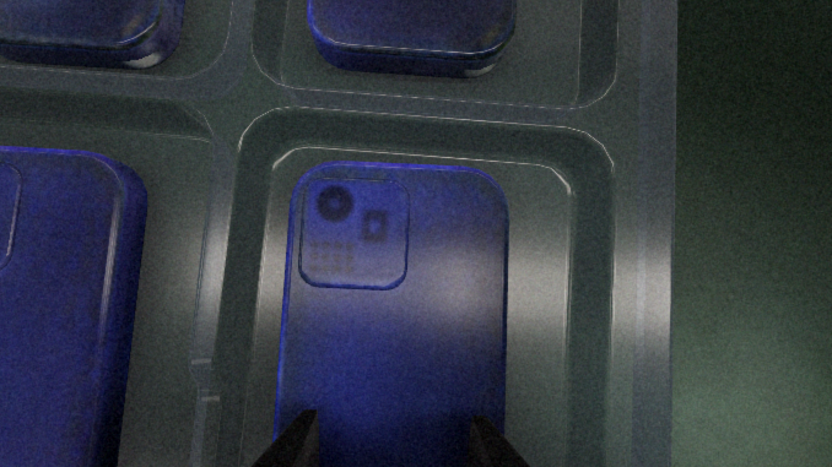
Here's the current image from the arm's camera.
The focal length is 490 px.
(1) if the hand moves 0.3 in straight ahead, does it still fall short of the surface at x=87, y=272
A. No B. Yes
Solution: B
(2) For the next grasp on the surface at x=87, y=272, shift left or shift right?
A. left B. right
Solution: A
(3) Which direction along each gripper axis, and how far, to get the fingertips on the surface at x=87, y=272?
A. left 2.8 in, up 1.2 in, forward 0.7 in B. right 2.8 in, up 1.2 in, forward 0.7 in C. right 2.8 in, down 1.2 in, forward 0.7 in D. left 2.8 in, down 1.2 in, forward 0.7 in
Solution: A
